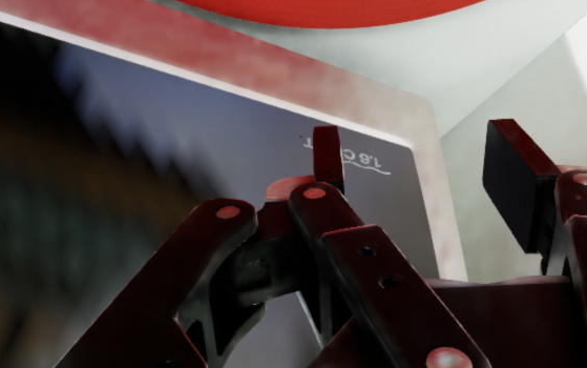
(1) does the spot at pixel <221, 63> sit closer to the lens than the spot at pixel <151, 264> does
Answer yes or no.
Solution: No
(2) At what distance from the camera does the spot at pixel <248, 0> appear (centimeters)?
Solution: About 30.7 centimeters
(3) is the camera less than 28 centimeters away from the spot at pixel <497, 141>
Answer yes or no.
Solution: Yes
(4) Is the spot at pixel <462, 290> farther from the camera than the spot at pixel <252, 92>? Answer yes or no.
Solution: No
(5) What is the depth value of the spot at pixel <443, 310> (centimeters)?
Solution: About 8.3 centimeters
